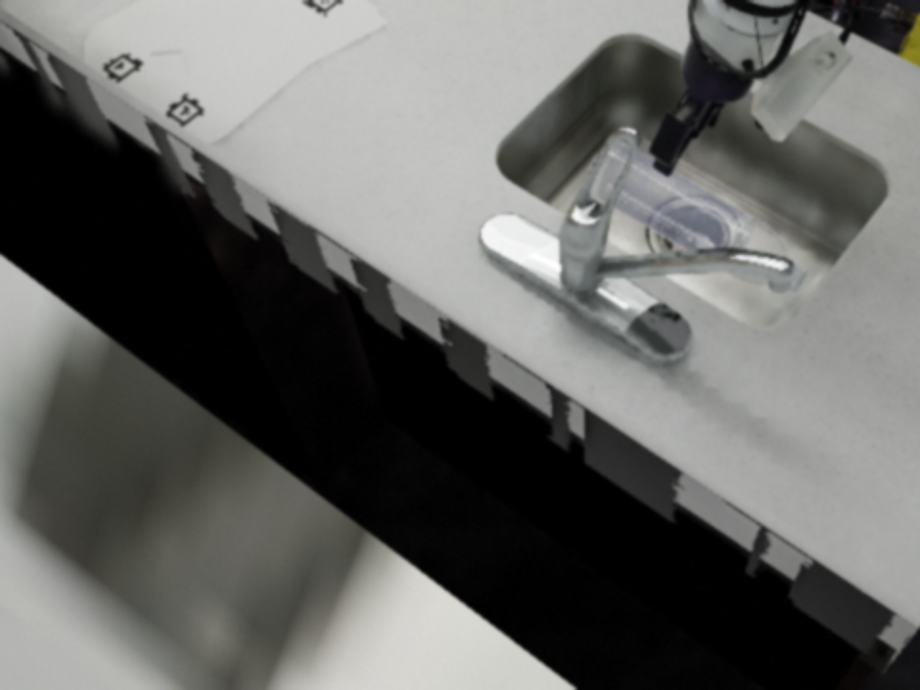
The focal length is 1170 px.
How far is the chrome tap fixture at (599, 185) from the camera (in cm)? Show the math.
True span ~ 13.9 cm
Edge pixels: (573, 267), (618, 128)
Span in the image = sqrt((618 - 573)**2 + (267 - 128)**2) = 146 px
Depth = focal length * true span / span in the image = 1170 * 13.9 / 146 = 111.4 cm
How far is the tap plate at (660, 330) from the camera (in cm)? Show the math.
True span ~ 25.6 cm
Edge pixels: (484, 221), (687, 350)
Span in the image = sqrt((687 - 484)**2 + (350 - 221)**2) = 241 px
Depth = focal length * true span / span in the image = 1170 * 25.6 / 241 = 124.3 cm
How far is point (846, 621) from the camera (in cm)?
99.2
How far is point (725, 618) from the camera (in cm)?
172.1
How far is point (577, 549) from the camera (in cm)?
192.7
